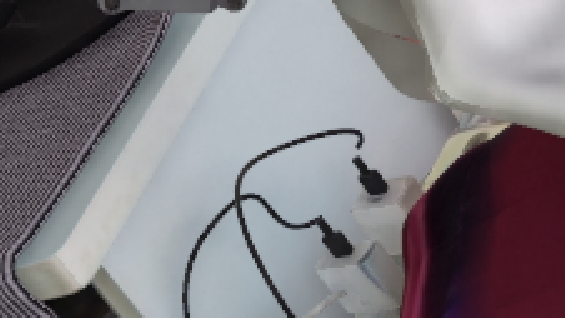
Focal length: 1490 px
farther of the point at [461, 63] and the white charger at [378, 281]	the white charger at [378, 281]
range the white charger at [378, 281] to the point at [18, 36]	0.311 meters
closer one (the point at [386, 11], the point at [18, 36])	the point at [386, 11]
